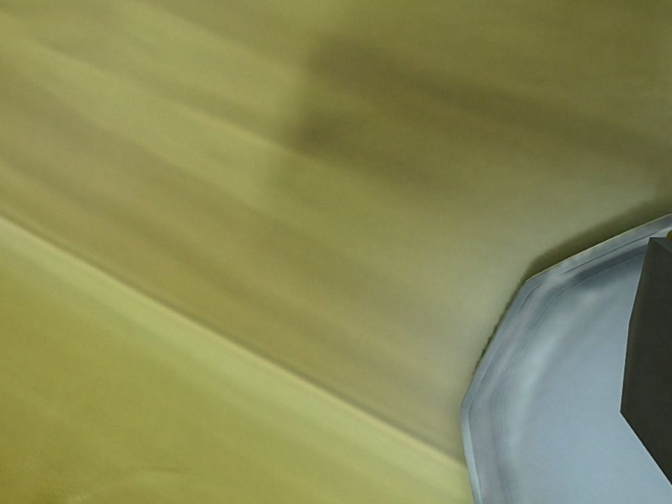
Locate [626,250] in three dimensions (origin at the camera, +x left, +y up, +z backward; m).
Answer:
(-0.065, 0.000, -0.163)

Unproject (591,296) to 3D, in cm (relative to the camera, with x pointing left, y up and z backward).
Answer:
(-6.0, -1.0, -17.1)

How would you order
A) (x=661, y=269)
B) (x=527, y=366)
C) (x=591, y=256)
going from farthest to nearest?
(x=527, y=366)
(x=591, y=256)
(x=661, y=269)

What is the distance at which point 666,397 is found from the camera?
3.24 inches

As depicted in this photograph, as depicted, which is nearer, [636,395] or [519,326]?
[636,395]

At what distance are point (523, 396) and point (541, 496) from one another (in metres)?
0.03

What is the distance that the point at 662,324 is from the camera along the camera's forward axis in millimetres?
84

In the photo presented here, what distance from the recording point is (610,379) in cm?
17.1

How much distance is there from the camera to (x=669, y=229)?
0.498 ft

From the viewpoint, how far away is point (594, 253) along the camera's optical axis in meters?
0.16

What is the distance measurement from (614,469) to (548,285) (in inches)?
1.90

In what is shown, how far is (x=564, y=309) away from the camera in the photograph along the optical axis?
17.4 cm

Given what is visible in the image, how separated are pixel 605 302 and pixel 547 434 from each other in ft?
0.12

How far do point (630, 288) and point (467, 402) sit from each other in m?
0.05

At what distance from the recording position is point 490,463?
0.18m

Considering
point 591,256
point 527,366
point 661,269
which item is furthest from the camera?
point 527,366

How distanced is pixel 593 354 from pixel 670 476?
9.4cm

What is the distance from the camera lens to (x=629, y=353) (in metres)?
0.09

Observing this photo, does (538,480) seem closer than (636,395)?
No

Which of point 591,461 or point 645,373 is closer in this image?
point 645,373

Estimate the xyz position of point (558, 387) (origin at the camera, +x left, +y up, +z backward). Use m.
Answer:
(-0.054, -0.033, -0.177)

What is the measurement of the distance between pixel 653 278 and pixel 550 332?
0.09m

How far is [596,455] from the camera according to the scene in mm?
175
